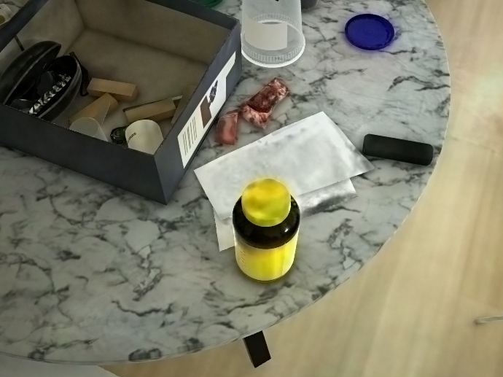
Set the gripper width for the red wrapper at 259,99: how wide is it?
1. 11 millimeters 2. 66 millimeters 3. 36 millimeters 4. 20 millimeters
3. 36 millimeters
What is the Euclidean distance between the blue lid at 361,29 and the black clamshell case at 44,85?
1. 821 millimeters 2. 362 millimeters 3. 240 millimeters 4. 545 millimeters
4. 545 millimeters
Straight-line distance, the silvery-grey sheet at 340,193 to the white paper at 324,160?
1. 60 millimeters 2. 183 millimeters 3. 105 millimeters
1. 60 millimeters
